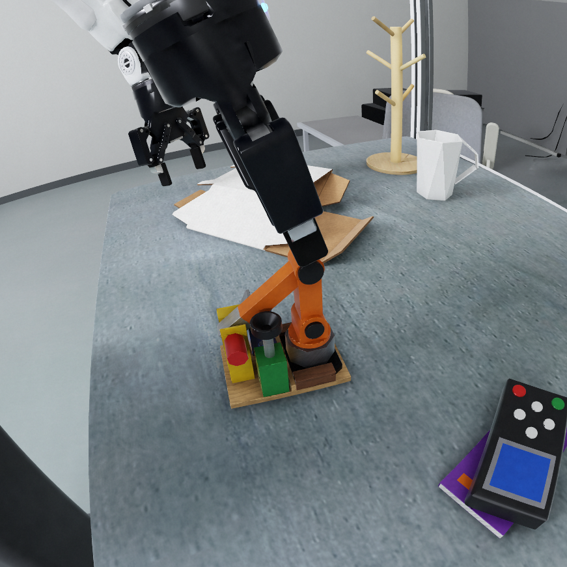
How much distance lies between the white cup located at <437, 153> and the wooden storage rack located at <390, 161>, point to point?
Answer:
approximately 20.0 cm
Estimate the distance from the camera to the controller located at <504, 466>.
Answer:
approximately 21.9 cm
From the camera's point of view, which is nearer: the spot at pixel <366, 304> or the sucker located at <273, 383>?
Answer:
the sucker located at <273, 383>
